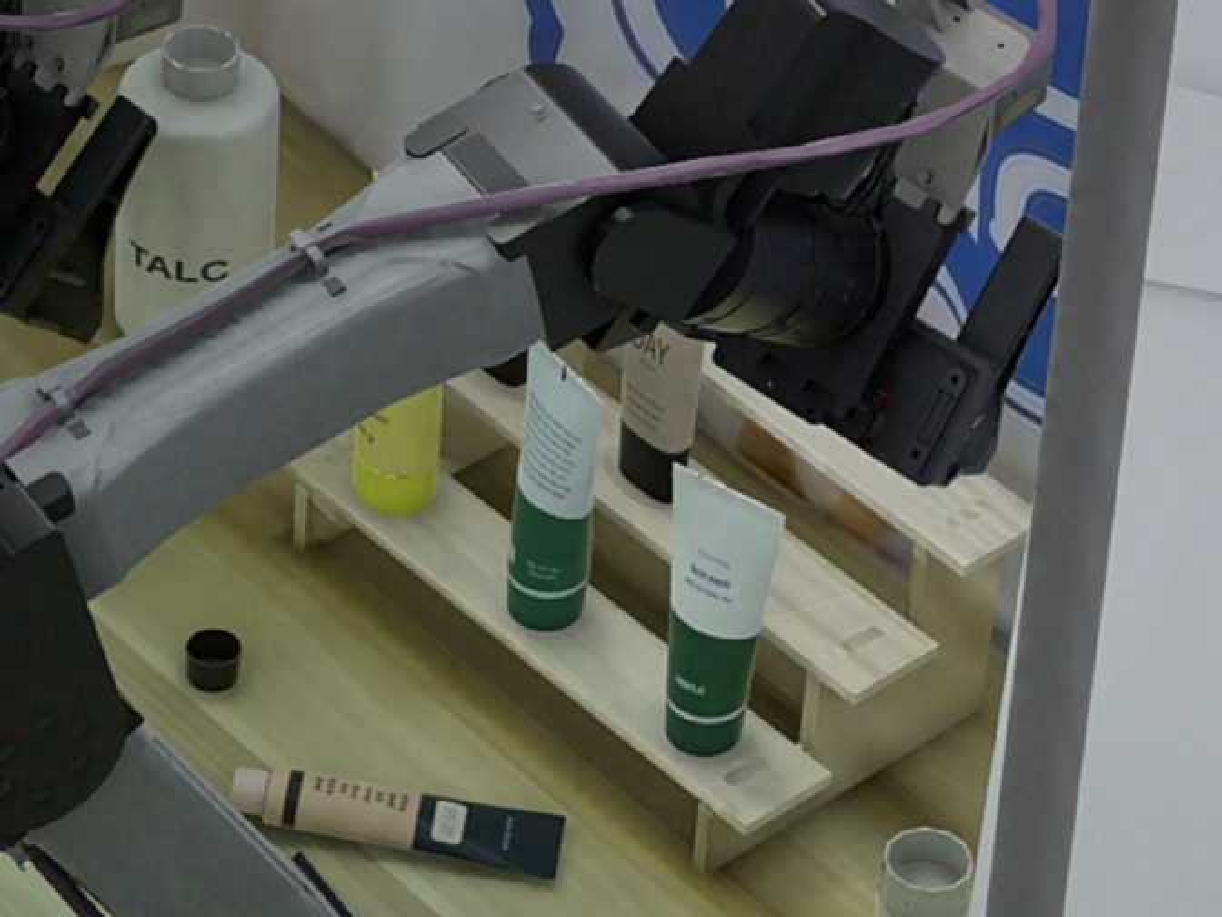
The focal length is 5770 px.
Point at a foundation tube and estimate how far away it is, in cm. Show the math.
Position in the image: (384, 821)
Endpoints: (232, 783), (559, 848)
Size in pixels = √((559 - 232)² + (848 - 783)²) = 333 px
Real size ≈ 13.4 cm
Depth = focal length · real size / size in pixels = 5770 · 13.4 / 333 = 232.2 cm
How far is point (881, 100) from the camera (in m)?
1.927
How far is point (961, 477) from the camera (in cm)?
235.3
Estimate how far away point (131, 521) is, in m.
1.833
